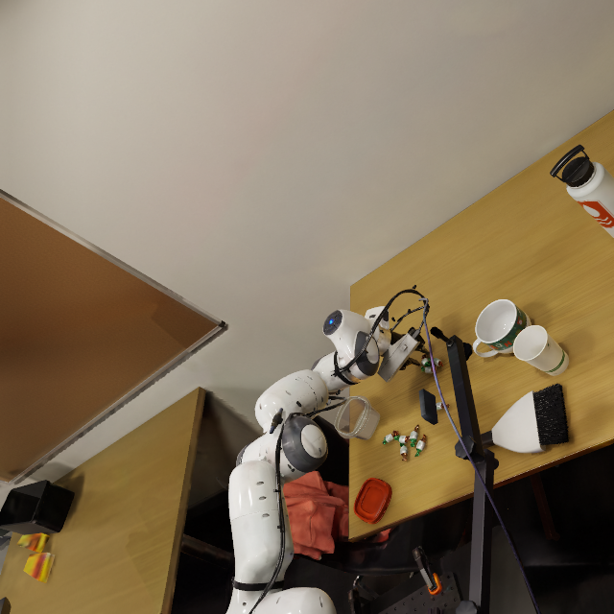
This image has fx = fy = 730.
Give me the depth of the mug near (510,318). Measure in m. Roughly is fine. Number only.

1.8

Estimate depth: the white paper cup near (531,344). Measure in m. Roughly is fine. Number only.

1.7

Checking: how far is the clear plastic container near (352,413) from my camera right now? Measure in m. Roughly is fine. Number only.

2.1

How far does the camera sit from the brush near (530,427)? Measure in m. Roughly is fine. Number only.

1.6

